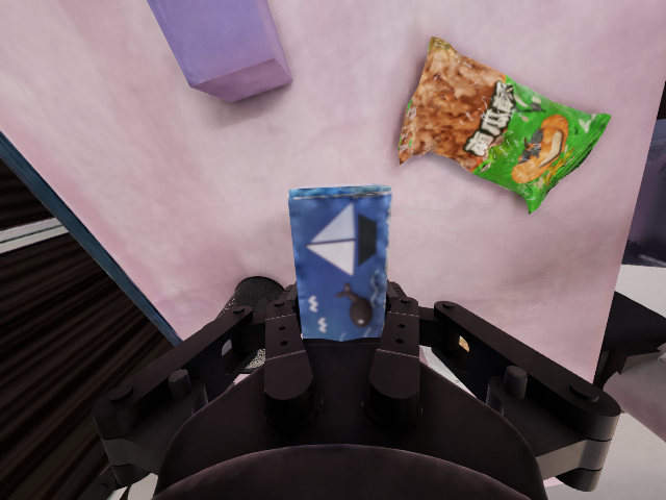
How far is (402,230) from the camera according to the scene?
11.25 inches

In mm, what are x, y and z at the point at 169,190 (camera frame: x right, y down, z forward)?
(-204, -75, 271)

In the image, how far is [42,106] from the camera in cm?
23.6

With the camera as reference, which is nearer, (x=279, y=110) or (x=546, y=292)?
(x=279, y=110)

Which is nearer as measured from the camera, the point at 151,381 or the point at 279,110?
the point at 151,381

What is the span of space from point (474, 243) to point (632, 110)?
190 millimetres

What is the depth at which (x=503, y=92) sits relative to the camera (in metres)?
0.192

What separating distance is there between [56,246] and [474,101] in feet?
2.822

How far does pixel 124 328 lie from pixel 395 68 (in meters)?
0.801

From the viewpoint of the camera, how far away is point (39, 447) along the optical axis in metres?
0.389

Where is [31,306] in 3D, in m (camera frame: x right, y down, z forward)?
(-0.623, 0.117, 0.450)

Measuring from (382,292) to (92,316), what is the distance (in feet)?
2.449

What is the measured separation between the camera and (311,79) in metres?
0.218

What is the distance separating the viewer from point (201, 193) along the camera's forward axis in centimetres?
27.2

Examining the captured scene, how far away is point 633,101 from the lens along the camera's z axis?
0.717 feet

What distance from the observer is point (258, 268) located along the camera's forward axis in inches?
12.50

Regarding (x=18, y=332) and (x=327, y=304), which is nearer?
(x=327, y=304)
